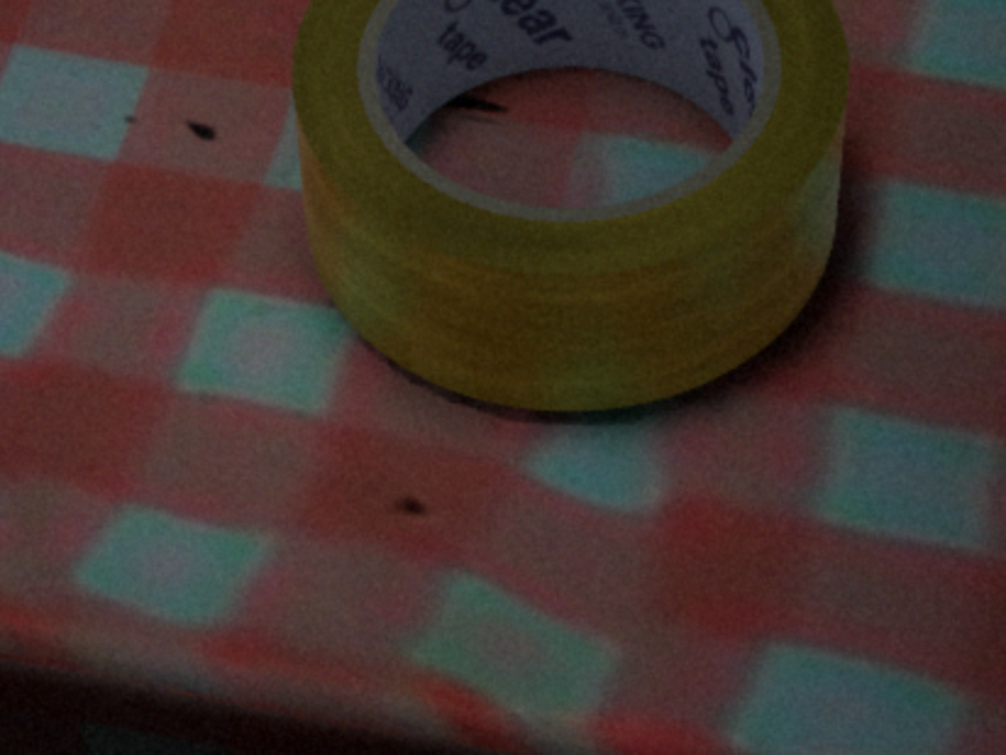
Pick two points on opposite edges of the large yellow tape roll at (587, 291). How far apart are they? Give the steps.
True size: about 10.5 cm
Edge pixels: (297, 140), (842, 140)
Size in pixels = 842 - 297 = 545 px
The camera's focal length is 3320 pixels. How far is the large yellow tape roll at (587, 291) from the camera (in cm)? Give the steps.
Distance = focal length * true size / size in pixels = 3320 * 10.5 / 545 = 64.0 cm
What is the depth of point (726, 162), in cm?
63.5
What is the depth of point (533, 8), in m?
0.698
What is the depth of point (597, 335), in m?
0.635
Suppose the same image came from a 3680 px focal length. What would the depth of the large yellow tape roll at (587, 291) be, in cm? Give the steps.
Distance = focal length * true size / size in pixels = 3680 * 10.5 / 545 = 70.9 cm
